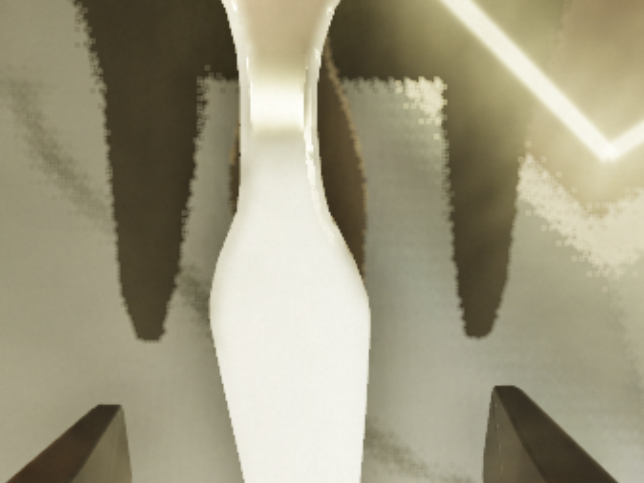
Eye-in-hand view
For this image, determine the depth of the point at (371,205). 3.9 inches
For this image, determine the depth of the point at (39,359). 4.6 inches
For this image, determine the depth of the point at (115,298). 4.3 inches
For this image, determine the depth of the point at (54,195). 3.9 inches
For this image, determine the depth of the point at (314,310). 3.7 inches
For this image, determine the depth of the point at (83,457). 3.7 inches
